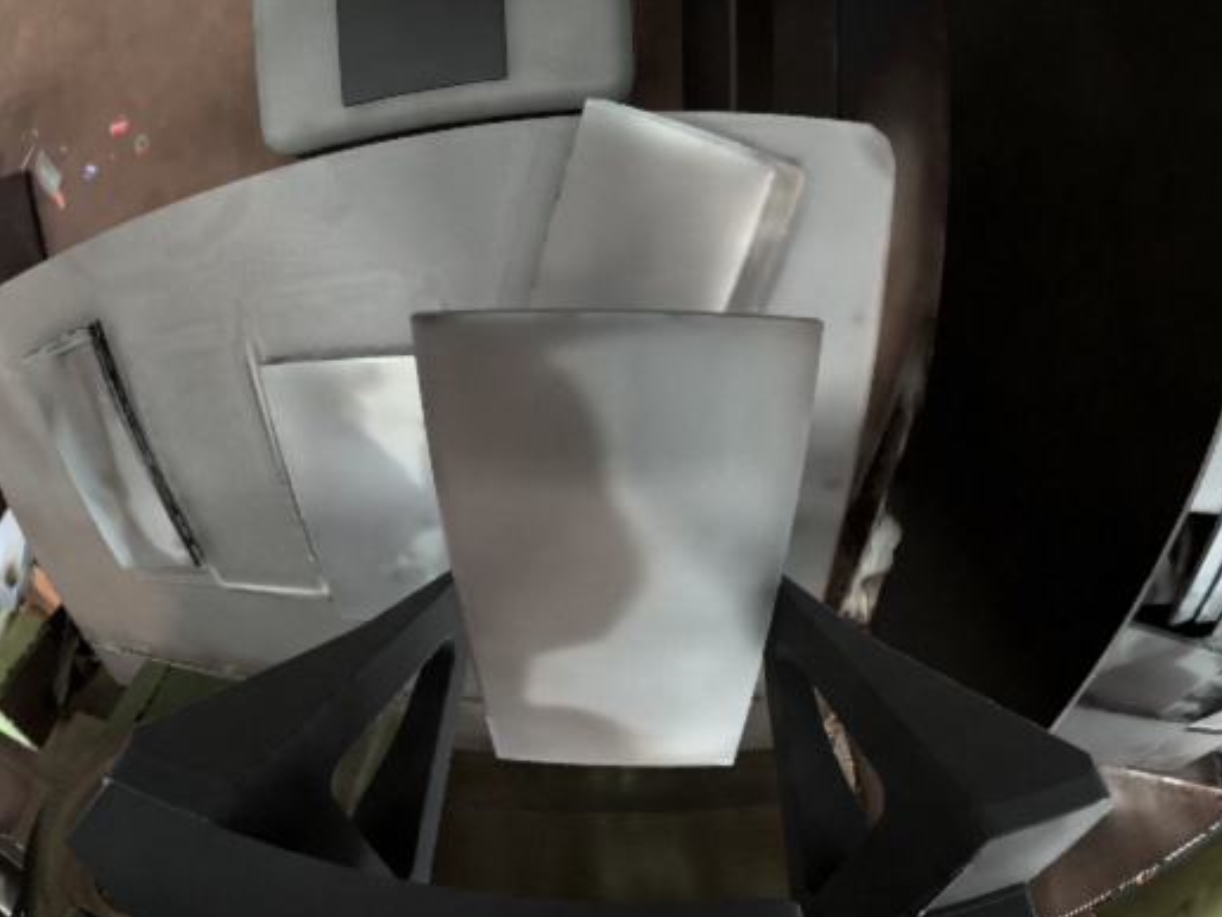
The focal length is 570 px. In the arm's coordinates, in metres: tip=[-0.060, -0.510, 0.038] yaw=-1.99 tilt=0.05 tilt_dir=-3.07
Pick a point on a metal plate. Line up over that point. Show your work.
Metal plate: at (72, 370)
Spot straight below the gripper: (616, 441)
Offset right in the image ≈ -0.213 m
Offset up in the image ≈ 0.040 m
Image right, in the arm's axes = (cos(yaw), sin(yaw)) = (cos(-1.99), sin(-1.99)) = (-0.407, -0.913)
Image up, in the arm's axes = (-sin(yaw), cos(yaw)) = (0.913, -0.407)
Move = offset right × image right + offset up × image up = -0.213 × (-0.407, -0.913) + 0.040 × (0.913, -0.407) = (0.123, 0.178) m
New position = tip + move = (-0.060, -0.510) + (0.123, 0.178) = (0.063, -0.332) m
Distance to move = √(0.123² + 0.178²) = 0.216 m
Lined up to begin with (within 0.02 m)? 0.216 ≥ 0.02, so no
